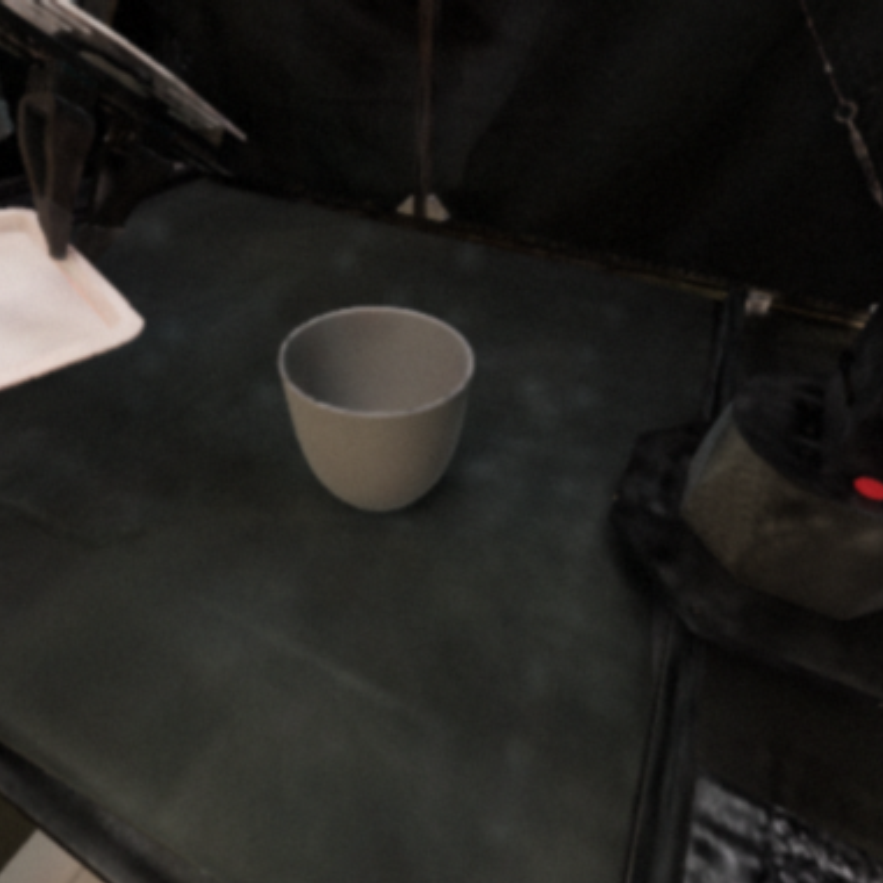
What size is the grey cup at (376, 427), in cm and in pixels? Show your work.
True size ~ 14.6 cm
Endpoints: (376, 306), (376, 510)
Size in the image = 510 - 306 = 204 px
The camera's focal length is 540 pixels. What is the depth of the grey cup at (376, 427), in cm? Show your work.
Distance from the camera = focal length * true size / size in the image = 540 * 14.6 / 204 = 38.6 cm
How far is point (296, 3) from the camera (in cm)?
71.1
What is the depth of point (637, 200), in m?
0.663
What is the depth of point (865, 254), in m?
0.594
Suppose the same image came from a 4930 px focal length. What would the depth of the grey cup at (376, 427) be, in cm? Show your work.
Distance from the camera = focal length * true size / size in the image = 4930 * 14.6 / 204 = 352.8 cm
